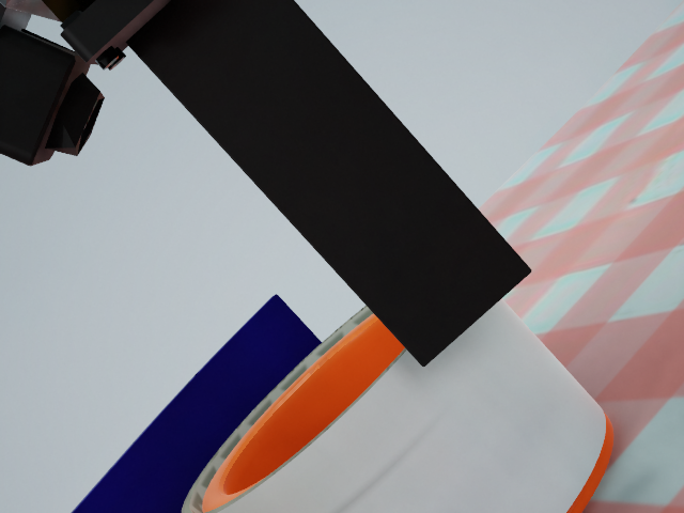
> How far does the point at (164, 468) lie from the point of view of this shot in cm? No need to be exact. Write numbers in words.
thirty-five centimetres
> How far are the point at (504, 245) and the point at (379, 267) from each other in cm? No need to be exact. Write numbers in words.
two centimetres
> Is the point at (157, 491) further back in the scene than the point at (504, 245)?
yes
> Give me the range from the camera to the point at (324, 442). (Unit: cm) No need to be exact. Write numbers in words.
twenty-five centimetres
